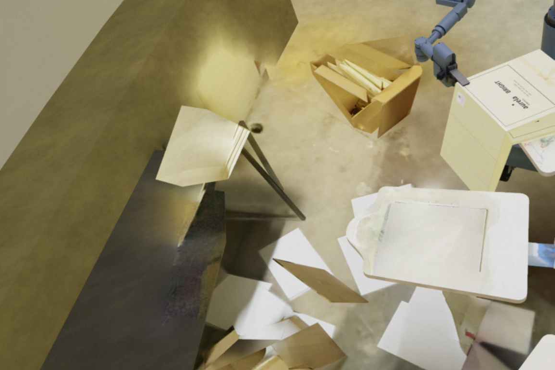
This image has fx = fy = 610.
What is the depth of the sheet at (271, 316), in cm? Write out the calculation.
Actual size ≈ 21.8 cm
Endpoints: (257, 339), (281, 301)
Size in pixels = √((281 - 257)² + (339 - 301)²) = 45 px
Depth = focal length × actual size / size in pixels = 610 × 21.8 / 45 = 295.5 cm
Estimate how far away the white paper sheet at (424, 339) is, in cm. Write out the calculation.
Actual size ≈ 35.3 cm
Endpoints: (388, 324), (466, 357)
Size in pixels = √((466 - 388)² + (357 - 324)²) = 85 px
Depth = focal length × actual size / size in pixels = 610 × 35.3 / 85 = 253.3 cm
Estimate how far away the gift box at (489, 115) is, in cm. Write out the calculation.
Actual size ≈ 52.7 cm
Endpoints: (448, 164), (544, 53)
Size in pixels = √((544 - 448)² + (164 - 53)²) = 147 px
Depth = focal length × actual size / size in pixels = 610 × 52.7 / 147 = 218.7 cm
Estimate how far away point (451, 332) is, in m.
2.682
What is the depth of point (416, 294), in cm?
284.8
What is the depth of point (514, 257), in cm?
183.7
